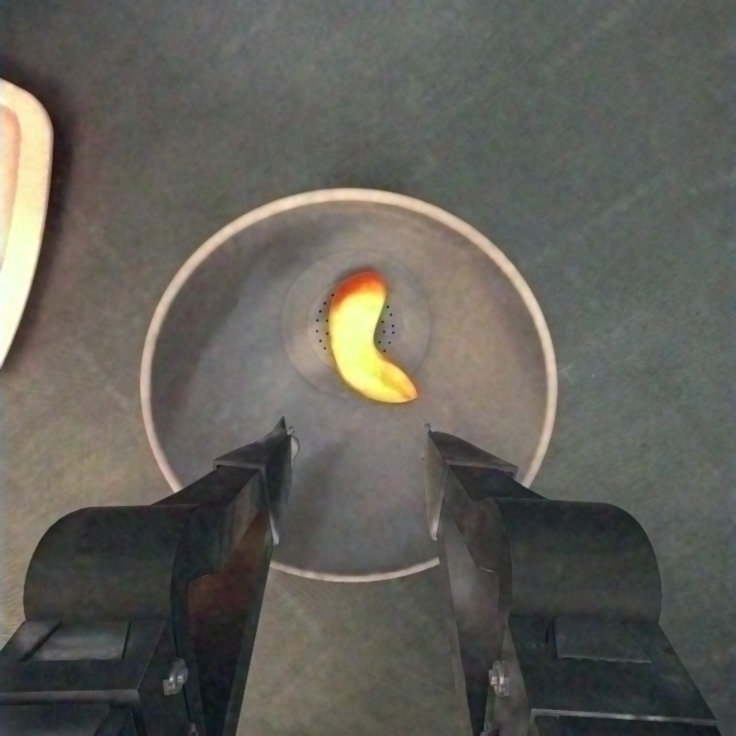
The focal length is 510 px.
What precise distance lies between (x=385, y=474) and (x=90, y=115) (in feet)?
0.67

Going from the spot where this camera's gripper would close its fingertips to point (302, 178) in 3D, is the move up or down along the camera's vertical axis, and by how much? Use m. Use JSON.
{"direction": "up", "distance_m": 0.111}

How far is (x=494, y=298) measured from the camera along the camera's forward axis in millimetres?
175

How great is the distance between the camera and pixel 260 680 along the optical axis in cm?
33.1

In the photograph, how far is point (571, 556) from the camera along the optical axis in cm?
6.7

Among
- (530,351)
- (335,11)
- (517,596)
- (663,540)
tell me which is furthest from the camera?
(663,540)

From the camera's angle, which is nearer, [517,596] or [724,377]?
[517,596]

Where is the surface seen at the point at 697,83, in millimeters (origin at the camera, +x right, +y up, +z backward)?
(144, 125, -225)

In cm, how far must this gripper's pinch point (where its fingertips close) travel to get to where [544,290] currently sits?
15.2

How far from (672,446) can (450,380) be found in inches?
5.52

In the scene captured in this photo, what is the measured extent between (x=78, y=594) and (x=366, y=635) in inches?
11.43

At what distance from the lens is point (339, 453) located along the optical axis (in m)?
0.24

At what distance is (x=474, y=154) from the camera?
0.765 ft

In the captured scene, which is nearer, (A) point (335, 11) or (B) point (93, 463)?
(A) point (335, 11)

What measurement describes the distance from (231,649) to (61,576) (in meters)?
0.04

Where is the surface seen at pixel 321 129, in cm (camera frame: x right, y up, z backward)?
(-2.1, 10.7, -23.0)

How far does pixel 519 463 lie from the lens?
165 mm

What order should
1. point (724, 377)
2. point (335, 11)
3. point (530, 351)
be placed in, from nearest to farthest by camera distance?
1. point (530, 351)
2. point (335, 11)
3. point (724, 377)

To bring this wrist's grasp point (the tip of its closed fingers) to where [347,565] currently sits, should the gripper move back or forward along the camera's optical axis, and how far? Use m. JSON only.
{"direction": "forward", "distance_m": 0.028}

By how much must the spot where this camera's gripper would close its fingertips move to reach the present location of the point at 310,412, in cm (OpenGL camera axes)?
(-2.6, 0.2, -10.4)

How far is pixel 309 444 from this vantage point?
9.27 inches

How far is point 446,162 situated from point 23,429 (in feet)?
0.85

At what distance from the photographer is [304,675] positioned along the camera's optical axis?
33.0 centimetres

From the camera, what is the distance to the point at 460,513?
0.323 feet

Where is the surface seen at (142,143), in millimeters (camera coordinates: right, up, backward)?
(-102, 101, -231)

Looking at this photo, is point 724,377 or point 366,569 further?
point 724,377

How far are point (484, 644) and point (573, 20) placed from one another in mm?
242
